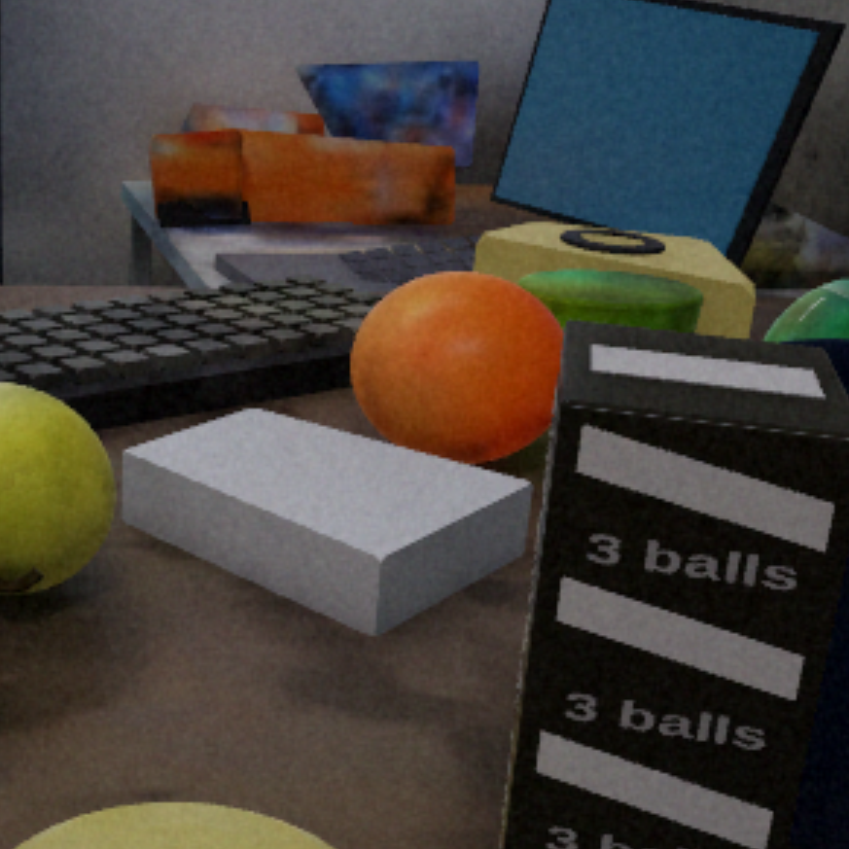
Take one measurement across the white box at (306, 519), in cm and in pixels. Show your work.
True span: about 11.8 cm
Edge pixels: (123, 470), (495, 570)
Span in pixels = sqrt((495 - 123)^2 + (570 - 470)^2) = 385 px
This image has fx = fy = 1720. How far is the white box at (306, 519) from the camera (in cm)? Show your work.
Depth = focal length * true span / span in pixels = 1720 * 11.8 / 385 = 52.7 cm
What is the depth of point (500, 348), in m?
0.56
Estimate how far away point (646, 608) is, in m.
0.26
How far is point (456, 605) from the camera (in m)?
0.49
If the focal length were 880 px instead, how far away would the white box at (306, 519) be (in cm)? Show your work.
Depth = focal length * true span / span in pixels = 880 * 11.8 / 385 = 27.0 cm
